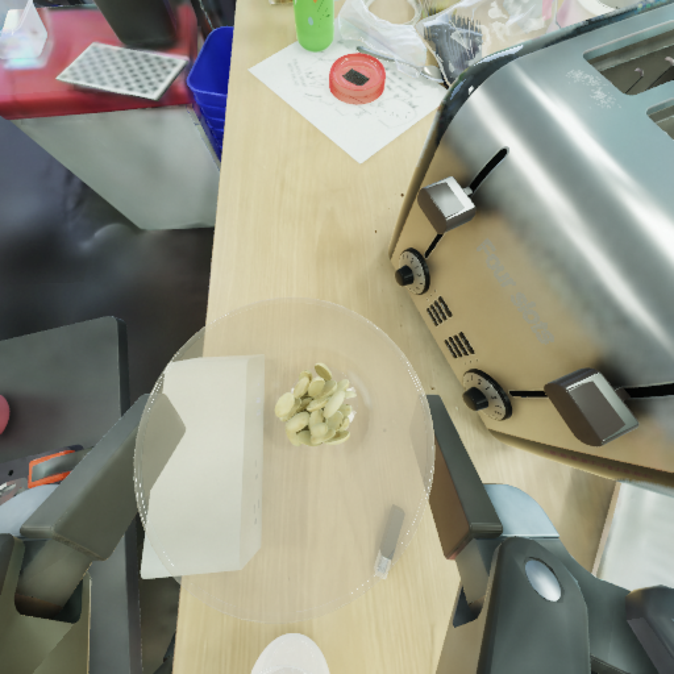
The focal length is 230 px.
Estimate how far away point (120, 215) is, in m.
1.201
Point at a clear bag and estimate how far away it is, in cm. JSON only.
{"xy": [352, 15], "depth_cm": 40.3}
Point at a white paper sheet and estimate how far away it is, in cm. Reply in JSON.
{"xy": [411, 98], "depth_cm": 37.3}
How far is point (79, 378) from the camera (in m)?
0.276
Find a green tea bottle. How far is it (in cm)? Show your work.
Location: (315, 32)
Edges: (294, 26), (334, 26)
Apparent span = 334 - 294 = 40 px
Real span: about 6.5 cm
Distance = focal length * real span / apparent span = 230 * 6.5 / 40 = 37.4 cm
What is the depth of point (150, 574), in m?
0.173
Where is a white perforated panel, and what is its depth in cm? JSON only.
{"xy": [138, 67], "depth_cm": 61.7}
